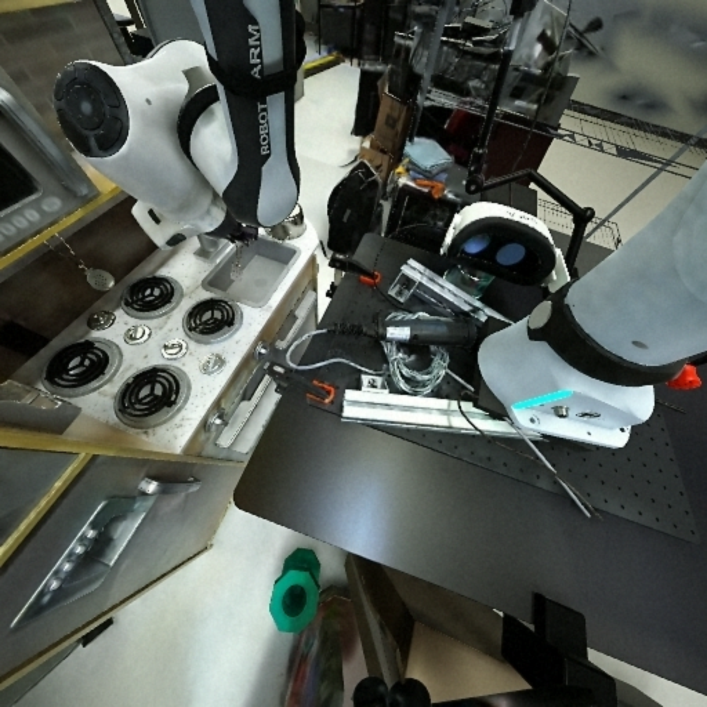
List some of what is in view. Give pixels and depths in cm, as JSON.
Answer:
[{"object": "grey cable", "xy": [396, 355], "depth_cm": 39.3}, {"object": "hanging utensil", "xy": [104, 274], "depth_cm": 51.6}, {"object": "green stand", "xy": [297, 576], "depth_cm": 65.5}, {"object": "white vr headset", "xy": [495, 236], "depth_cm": 44.1}]

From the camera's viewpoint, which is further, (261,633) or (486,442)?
(261,633)

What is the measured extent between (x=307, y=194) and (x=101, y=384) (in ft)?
5.975

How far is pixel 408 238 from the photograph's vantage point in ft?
4.607

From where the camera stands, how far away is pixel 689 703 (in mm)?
779

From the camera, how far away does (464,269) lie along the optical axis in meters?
0.482

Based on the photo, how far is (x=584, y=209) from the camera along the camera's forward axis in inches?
18.53

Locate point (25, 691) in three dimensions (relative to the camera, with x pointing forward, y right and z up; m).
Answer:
(0.577, -0.798, -0.821)

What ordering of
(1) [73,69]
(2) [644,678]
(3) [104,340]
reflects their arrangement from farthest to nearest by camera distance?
1. (2) [644,678]
2. (3) [104,340]
3. (1) [73,69]

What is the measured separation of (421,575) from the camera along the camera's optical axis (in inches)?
11.67

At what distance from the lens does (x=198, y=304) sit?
0.576 m

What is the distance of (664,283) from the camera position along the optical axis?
17.8cm

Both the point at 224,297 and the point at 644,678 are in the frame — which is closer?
the point at 224,297

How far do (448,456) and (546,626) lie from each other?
19.6 centimetres

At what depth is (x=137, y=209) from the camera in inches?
13.74

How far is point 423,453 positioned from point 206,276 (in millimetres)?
673

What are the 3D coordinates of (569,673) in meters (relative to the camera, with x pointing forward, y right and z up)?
(0.239, 0.218, -0.322)

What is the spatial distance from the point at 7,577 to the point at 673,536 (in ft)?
2.733
